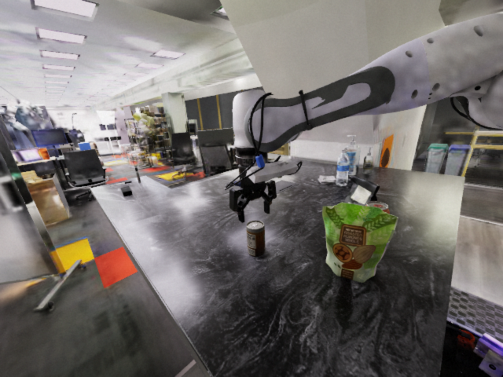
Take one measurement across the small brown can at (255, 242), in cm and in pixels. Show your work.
Real size ≈ 11.1 cm
Edge pixels: (255, 220), (256, 256)
Apparent size = √((256 - 255)² + (256 - 220)²) = 36 px
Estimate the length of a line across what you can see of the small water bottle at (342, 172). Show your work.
Real size ≈ 19.1 cm
Edge pixels: (341, 186), (344, 153)
Apparent size = √((344 - 341)² + (186 - 153)²) = 33 px
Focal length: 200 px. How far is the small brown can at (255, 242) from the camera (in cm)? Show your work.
Distance from the camera = focal length × real size / apparent size = 200 × 11.1 / 36 = 61.7 cm
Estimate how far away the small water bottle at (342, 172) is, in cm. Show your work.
Distance from the camera = focal length × real size / apparent size = 200 × 19.1 / 33 = 115.8 cm
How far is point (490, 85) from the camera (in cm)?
31.0
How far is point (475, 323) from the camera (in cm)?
62.4
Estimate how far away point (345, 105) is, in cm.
33.3
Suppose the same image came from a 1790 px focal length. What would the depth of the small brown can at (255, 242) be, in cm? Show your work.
Distance from the camera = focal length × real size / apparent size = 1790 × 11.1 / 36 = 551.9 cm
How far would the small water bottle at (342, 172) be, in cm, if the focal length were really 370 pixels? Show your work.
Distance from the camera = focal length × real size / apparent size = 370 × 19.1 / 33 = 214.2 cm
